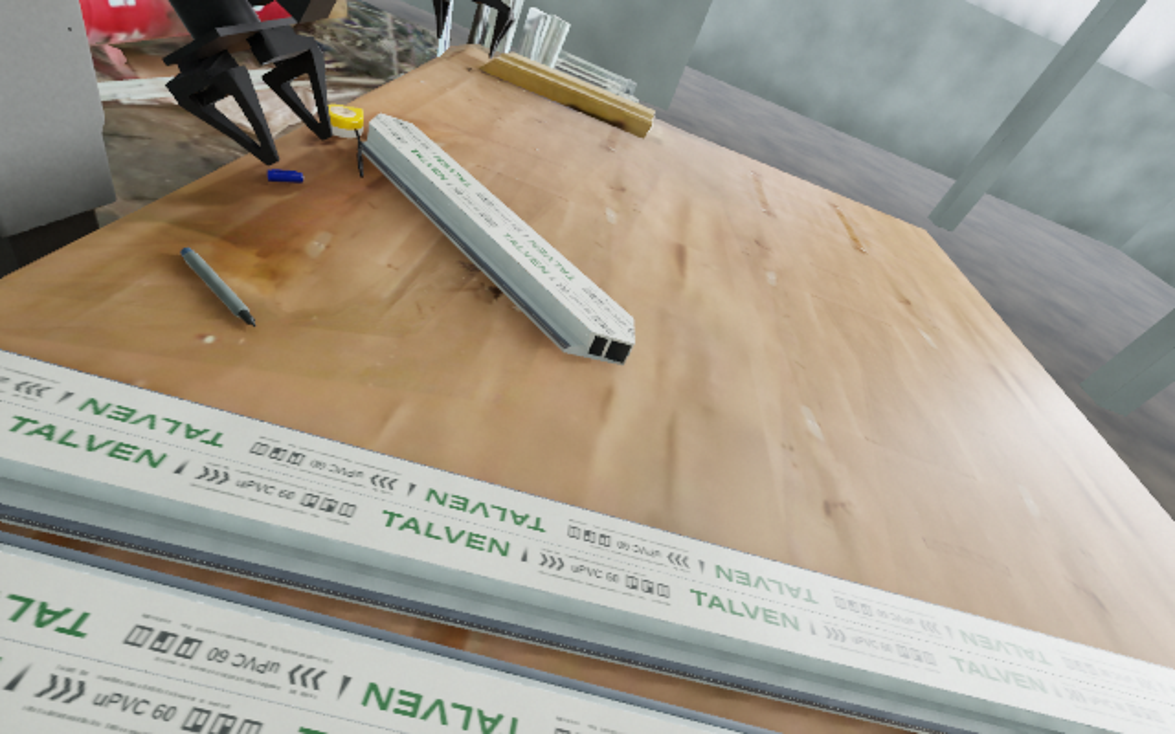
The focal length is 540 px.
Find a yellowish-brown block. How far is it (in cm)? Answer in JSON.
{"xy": [518, 66], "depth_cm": 138.7}
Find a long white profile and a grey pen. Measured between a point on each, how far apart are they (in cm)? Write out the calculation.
Long white profile: at (955, 663), depth ≈ 46.2 cm
Grey pen: at (188, 252), depth ≈ 55.5 cm
Gap across the image ≈ 80.8 cm
Depth gap = 55.5 − 46.2 = 9.3 cm
Distance = √(gap across the image² + depth gap²) = √(80.8² + 9.3²) = 81.3 cm
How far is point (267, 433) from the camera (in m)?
0.41
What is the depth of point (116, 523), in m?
0.36
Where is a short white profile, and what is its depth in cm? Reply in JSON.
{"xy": [575, 305], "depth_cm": 67.3}
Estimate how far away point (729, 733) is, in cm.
38.6
